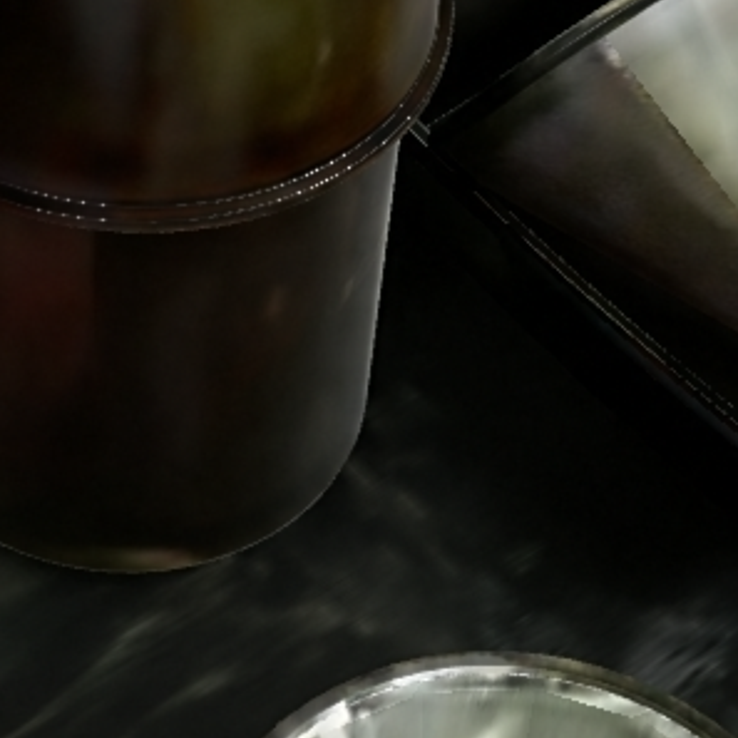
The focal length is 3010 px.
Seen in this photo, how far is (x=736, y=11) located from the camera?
1.962 ft

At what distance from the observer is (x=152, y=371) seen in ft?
1.816

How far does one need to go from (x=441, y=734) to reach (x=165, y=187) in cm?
10.3

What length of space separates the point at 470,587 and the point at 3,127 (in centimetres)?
15.9

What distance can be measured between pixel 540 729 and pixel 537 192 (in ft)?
0.509

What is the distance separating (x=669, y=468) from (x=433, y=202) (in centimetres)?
7.7

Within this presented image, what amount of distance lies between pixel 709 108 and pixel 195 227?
135 millimetres

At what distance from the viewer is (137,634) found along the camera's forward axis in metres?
0.597

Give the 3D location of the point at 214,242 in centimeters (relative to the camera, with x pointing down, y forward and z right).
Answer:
(-2.2, 53.0, -2.7)

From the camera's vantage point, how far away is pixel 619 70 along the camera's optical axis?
0.598m

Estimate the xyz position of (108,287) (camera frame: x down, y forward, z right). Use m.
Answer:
(-0.015, 0.535, -0.046)

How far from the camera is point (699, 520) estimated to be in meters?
0.626

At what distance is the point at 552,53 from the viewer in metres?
0.593

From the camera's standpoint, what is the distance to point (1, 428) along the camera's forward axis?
57.4 centimetres

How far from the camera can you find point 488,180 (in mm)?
635

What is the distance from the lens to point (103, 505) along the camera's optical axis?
58.5 centimetres

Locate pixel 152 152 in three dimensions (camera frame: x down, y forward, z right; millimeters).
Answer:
(-36, 504, -36)
